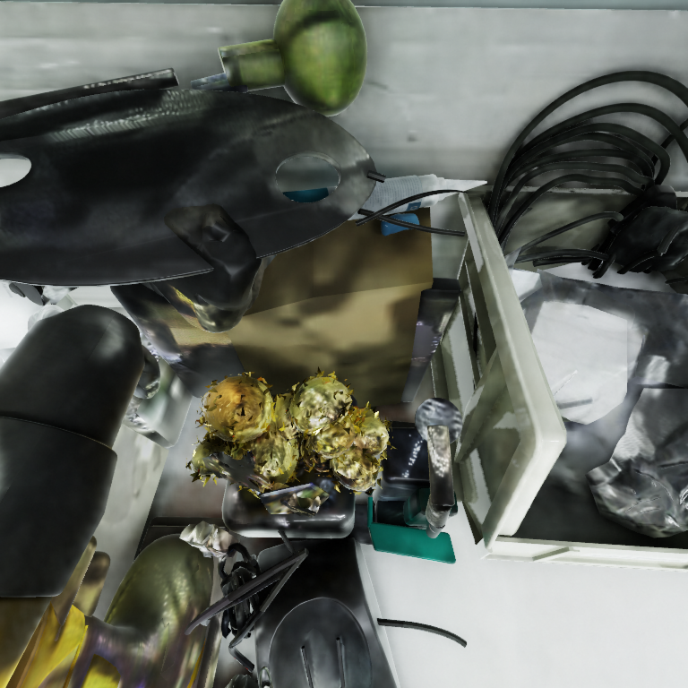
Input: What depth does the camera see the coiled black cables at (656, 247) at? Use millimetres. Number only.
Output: 274
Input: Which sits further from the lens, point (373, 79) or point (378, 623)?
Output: point (373, 79)
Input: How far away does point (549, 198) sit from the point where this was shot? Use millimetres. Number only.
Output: 275
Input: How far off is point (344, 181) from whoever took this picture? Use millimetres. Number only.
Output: 207
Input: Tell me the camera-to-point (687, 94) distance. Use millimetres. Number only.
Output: 221
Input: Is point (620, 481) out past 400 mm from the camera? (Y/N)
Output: N
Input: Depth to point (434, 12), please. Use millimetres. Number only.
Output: 206
